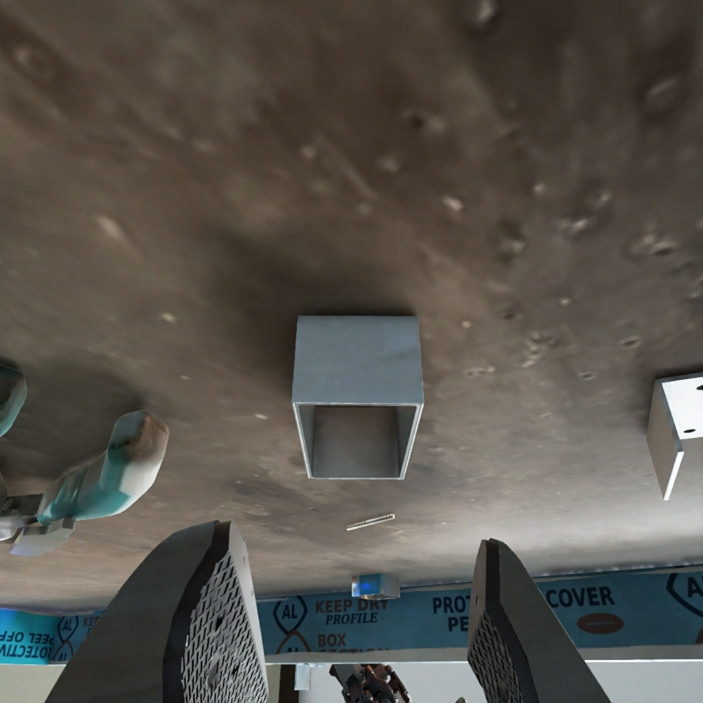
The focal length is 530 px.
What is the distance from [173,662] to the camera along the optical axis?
0.217 feet

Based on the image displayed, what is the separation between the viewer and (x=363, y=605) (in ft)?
1.421

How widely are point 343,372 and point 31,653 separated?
2.214 ft

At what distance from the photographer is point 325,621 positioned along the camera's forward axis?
17.47 inches

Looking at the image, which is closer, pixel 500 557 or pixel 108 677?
pixel 108 677

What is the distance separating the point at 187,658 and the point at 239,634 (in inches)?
0.89

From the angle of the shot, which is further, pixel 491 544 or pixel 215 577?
pixel 491 544

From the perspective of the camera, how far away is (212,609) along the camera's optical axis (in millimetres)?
77

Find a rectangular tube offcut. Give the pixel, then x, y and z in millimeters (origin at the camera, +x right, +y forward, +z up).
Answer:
(331, 442), at (-5, 144, -24)

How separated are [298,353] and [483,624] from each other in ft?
0.195

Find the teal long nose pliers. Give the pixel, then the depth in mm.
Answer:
(121, 470), 139 mm

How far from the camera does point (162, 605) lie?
7.1cm

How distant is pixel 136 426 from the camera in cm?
13.5

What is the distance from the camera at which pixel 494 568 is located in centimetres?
9.7

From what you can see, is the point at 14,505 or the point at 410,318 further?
the point at 14,505

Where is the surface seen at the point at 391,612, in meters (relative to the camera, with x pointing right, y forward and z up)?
(0.031, 0.418, -0.204)

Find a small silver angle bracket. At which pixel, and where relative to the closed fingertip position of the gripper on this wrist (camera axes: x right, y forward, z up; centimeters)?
(683,393), offset (8.2, 2.3, 2.9)

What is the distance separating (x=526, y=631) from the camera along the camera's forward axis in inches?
3.45

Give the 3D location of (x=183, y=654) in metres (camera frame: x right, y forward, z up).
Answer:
(-0.021, 0.067, -0.038)
